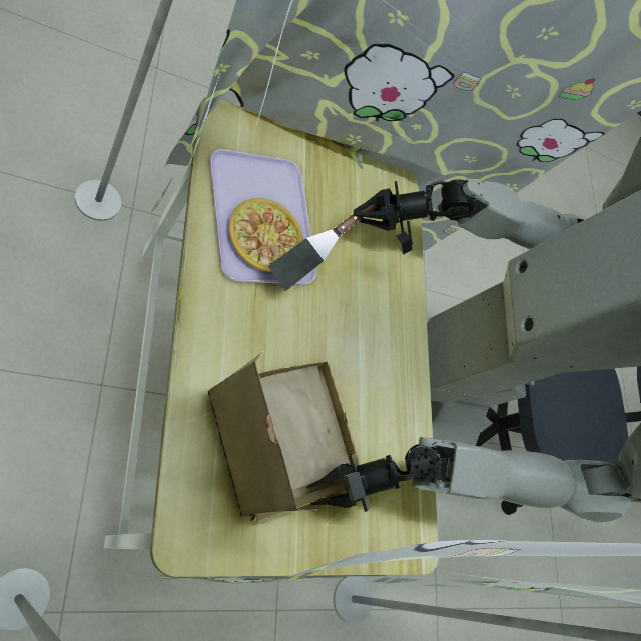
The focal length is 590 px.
Is the brown cardboard pizza box at <259, 459> located more distant from the camera compared to the spot at pixel <590, 356>?
Answer:
nope
the depth at the spot at pixel <256, 306>?
Answer:
About 47.9 inches from the camera.
Compute the depth of the metal spatula at <289, 275> in camera coordinates.
Answer:
47.5 inches.
Between the metal spatula at <289, 275> and the brown cardboard pizza box at <259, 459>, how far is it?
Answer:
Somewhere around 16.4 inches.
